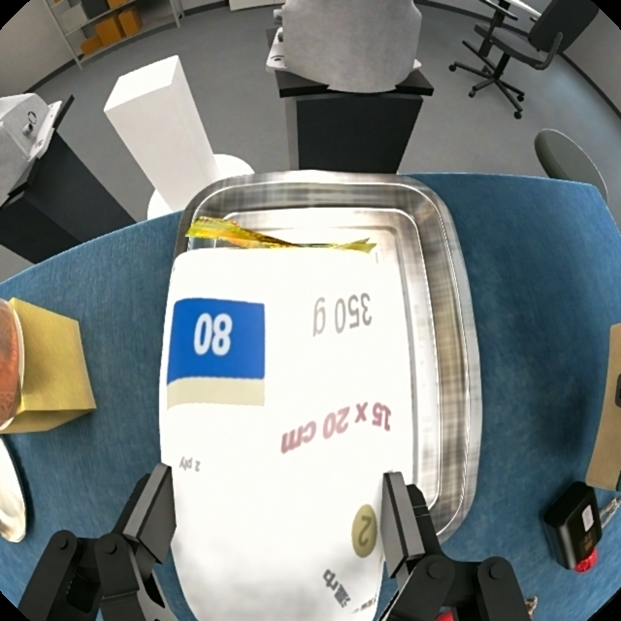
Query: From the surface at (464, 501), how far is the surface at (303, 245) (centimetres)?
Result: 17.6 cm.
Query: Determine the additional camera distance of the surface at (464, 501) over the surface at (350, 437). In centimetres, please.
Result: 3.9 cm.
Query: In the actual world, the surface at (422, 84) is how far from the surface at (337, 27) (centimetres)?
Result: 11.9 cm.
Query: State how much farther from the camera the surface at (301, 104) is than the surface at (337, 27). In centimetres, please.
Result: 7.0 cm.
